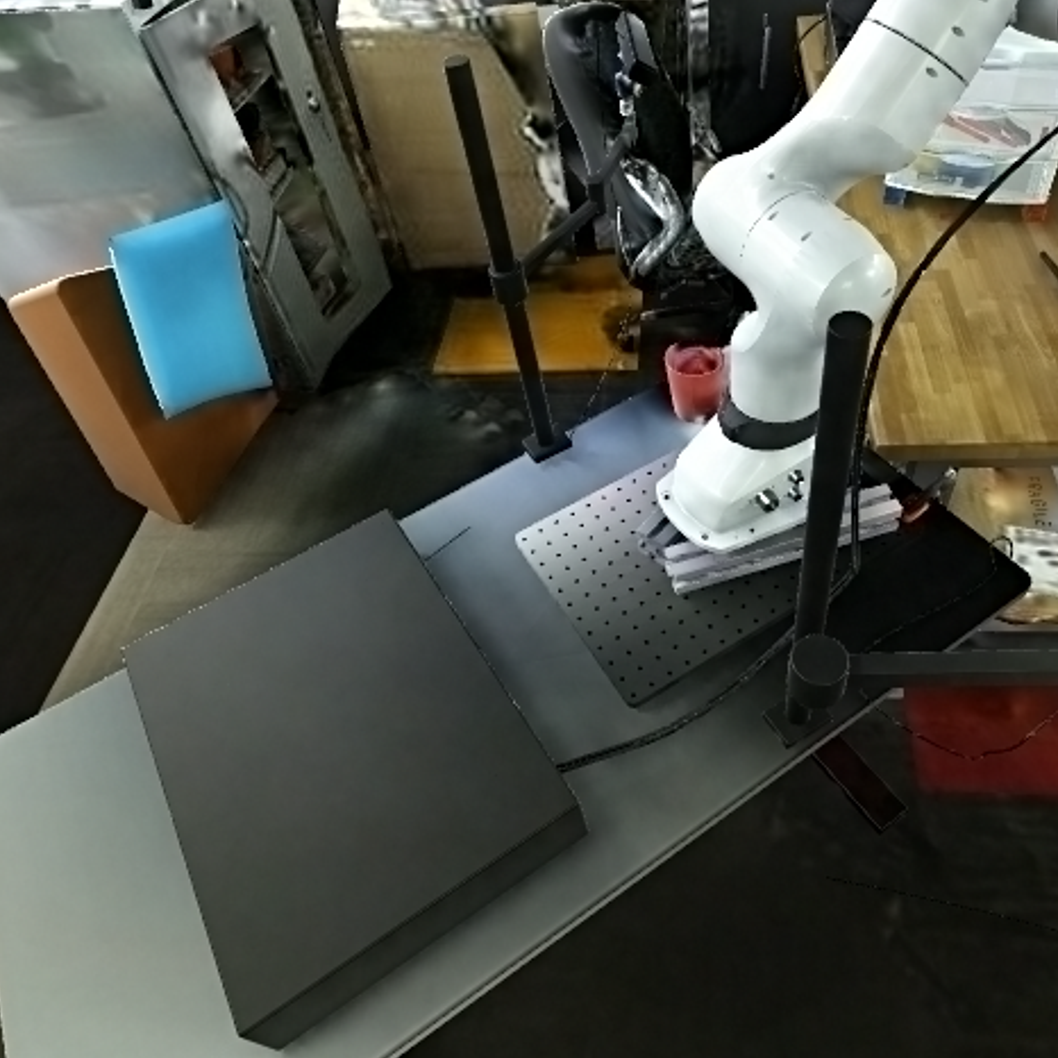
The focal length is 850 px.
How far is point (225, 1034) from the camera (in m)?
0.817
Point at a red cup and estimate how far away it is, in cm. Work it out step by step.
Pixel: (704, 380)
Opposite edges: (694, 341), (694, 423)
Size in the image = 423 - 341 = 82 px
Real size ~ 12.2 cm
Depth = focal length * real size / size in the image = 850 * 12.2 / 82 = 126.5 cm
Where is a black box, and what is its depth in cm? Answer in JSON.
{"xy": [298, 866], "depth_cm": 82.4}
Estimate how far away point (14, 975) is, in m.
0.871
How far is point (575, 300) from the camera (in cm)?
276.4
